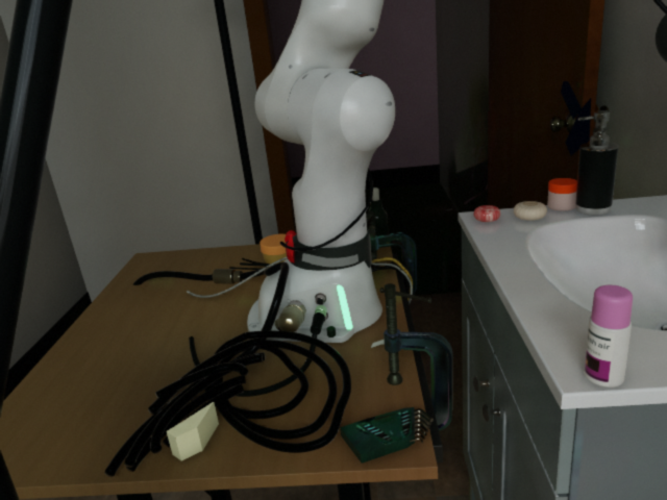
- depth of point (172, 443)
- 23.7 inches
- Guess how far the jar at (556, 199) is from the lens.
- 42.0 inches
- Checking: how far is the cream-white block at (196, 434) from the cabinet door at (477, 382)?
- 22.0 inches
- Need depth of the white container at (613, 356) from the camera.
- 21.8 inches
- camera to the cabinet door at (477, 382) distance pls
- 38.2 inches
- What's the range from the camera to point (602, 180)?
- 39.4 inches
- Find the distance between the cream-white block at (196, 434) and the camera.
- 23.9 inches
